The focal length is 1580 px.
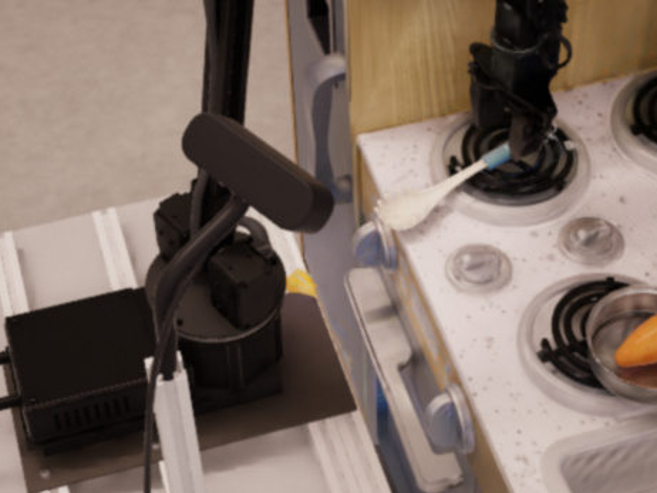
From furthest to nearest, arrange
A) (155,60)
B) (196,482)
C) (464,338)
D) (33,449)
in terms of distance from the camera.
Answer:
(155,60) > (464,338) > (33,449) > (196,482)

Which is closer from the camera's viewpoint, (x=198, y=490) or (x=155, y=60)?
(x=198, y=490)

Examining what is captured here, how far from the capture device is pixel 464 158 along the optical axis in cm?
132.8

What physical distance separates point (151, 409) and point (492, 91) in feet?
1.595

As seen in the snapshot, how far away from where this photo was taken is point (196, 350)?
1103 mm

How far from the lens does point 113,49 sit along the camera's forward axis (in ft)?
7.814

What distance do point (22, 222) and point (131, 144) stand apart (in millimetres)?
201

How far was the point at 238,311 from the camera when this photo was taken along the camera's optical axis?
1066 millimetres

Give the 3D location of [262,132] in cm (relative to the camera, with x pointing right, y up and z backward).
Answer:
(-9.4, 16.2, -225.1)

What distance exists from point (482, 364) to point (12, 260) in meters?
0.380

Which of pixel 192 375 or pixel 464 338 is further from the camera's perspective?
pixel 464 338

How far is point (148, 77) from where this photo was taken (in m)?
2.337

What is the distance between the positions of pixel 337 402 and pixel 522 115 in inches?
10.35

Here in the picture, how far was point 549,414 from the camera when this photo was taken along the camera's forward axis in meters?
1.172

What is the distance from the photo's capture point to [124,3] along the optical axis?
2.452m

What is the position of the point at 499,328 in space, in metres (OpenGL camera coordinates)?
(0.133, -0.064, -1.227)

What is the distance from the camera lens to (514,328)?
4.025 ft

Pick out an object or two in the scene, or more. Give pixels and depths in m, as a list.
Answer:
- panel knob [442, 408]: 1.228 m
- stove knob [589, 242]: 1.268 m
- cream utensil [397, 213]: 1.305 m
